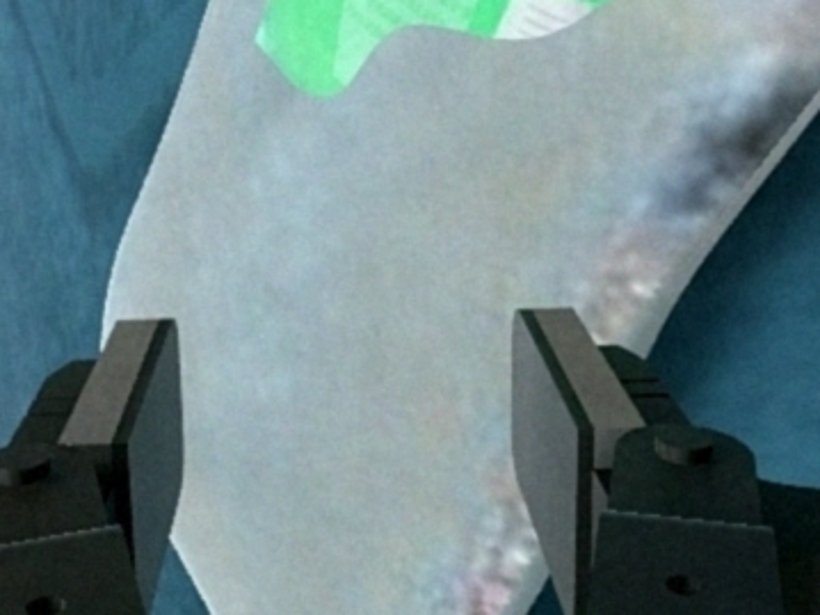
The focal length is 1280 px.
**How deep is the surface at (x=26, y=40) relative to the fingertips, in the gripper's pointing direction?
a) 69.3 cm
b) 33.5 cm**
b)

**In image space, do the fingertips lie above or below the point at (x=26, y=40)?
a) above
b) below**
b)

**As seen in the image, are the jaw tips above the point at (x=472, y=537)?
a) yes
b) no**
a)

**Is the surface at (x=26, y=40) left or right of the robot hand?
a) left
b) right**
a)

